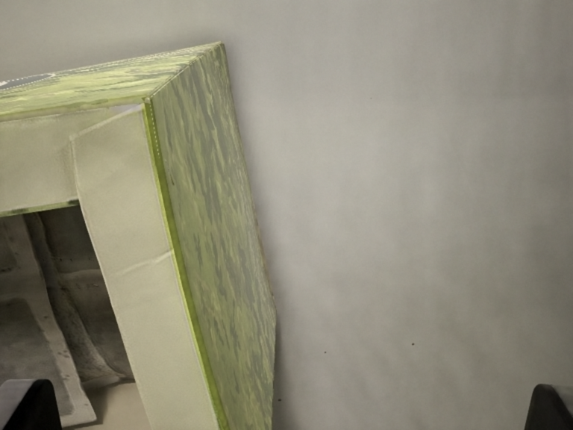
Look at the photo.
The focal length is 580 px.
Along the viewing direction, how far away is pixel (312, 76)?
approx. 24.1 cm
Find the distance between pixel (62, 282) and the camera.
approx. 21.4 cm
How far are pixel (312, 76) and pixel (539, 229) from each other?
approx. 12.6 cm
